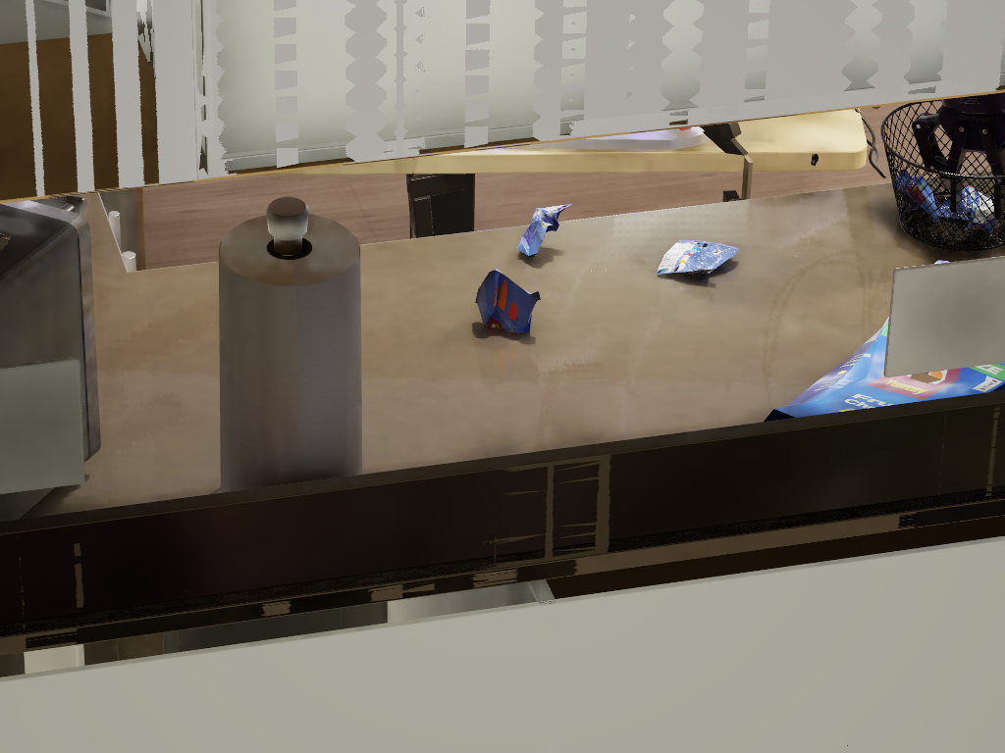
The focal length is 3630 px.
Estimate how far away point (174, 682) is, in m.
3.261
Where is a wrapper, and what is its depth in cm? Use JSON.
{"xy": [495, 294], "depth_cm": 365.1}
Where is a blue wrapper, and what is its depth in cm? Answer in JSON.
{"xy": [532, 234], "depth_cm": 379.0}
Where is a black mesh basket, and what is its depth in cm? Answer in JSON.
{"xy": [923, 234], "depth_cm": 384.9}
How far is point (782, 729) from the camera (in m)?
3.477
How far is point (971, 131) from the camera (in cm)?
378.6
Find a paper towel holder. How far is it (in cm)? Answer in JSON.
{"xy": [280, 225], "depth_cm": 317.2}
